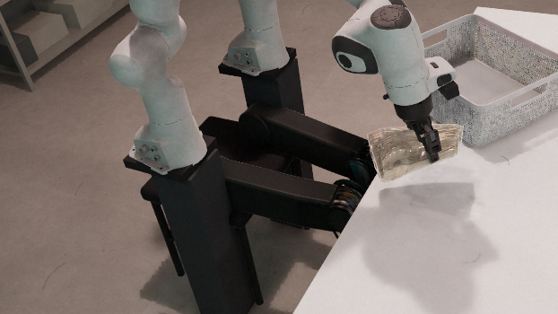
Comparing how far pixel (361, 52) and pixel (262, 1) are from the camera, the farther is pixel (262, 1).
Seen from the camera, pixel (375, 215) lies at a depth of four feet.
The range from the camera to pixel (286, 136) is seven feet.
